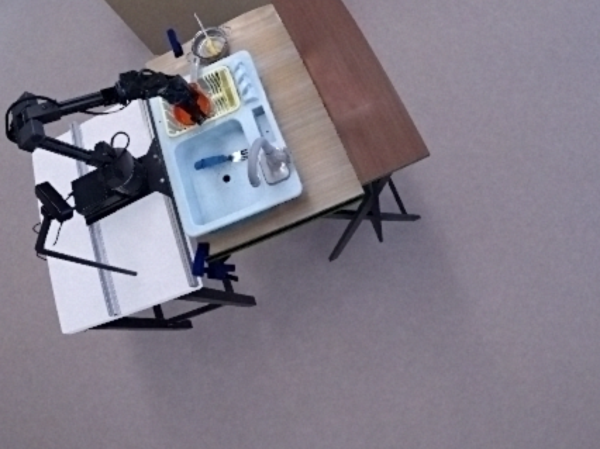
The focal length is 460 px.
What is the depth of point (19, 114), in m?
0.784
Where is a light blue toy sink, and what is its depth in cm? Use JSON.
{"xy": [252, 179], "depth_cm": 83.3}
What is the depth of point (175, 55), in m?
1.241
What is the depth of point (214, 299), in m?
1.310
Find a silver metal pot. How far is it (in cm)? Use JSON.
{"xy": [200, 47], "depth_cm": 123.3}
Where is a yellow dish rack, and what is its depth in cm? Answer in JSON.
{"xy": [231, 95], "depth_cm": 108.7}
